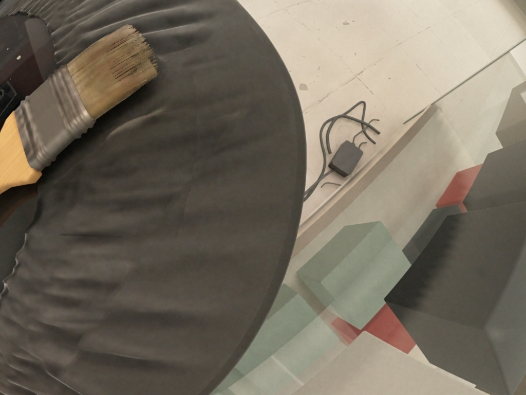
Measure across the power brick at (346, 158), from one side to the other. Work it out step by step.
Actual size ≈ 5.6 cm
Opposite edges: (335, 152), (356, 165)
Apparent size = √((356 - 335)² + (165 - 152)²) = 25 px
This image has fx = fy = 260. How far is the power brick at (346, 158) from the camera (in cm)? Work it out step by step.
Depth = focal length × actual size / apparent size = 260 × 5.6 / 25 = 58.2 cm
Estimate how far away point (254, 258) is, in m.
0.09
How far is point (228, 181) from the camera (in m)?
0.09
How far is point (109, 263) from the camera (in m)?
0.08
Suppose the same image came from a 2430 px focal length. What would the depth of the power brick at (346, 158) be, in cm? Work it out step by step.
Depth = focal length × actual size / apparent size = 2430 × 5.6 / 25 = 544.3 cm
